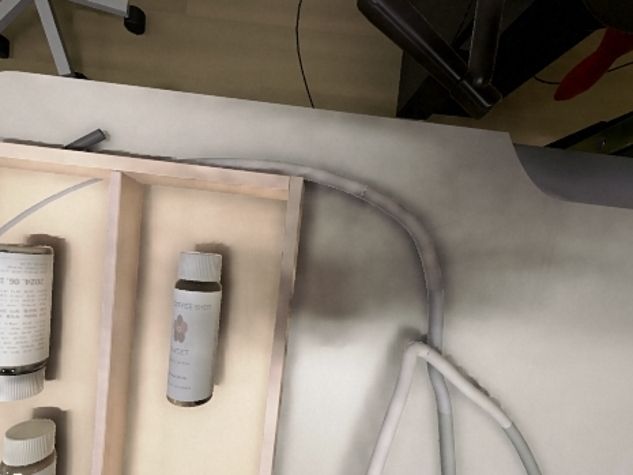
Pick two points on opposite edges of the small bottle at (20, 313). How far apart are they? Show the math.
Physical size ≈ 7.8 cm
Edge pixels: (17, 399), (23, 243)
Size in pixels = √((23 − 17)² + (399 − 243)²) = 156 px
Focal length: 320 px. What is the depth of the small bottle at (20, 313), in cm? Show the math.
Distance = focal length × physical size ÷ size in pixels = 320 × 7.8 ÷ 156 = 16.0 cm
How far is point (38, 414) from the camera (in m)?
0.182
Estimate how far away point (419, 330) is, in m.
0.191
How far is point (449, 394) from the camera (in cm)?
19.4
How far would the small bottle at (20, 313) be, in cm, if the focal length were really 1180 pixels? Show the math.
Distance = focal length × physical size ÷ size in pixels = 1180 × 7.8 ÷ 156 = 59.0 cm
